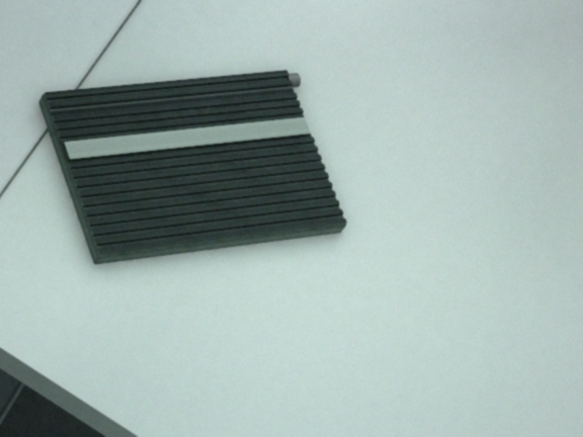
From the viewpoint of this photo, pixel 293,85 is 206 cm away.
From the viewpoint of this photo, pixel 54,291 is 188 cm away.
From the viewpoint of this photo, the dark ribbed slab at 242,173 is 199 cm away.
From the viewpoint of this photo, pixel 431,26 is 217 cm away.
From the viewpoint of this photo, pixel 492,294 is 204 cm away.
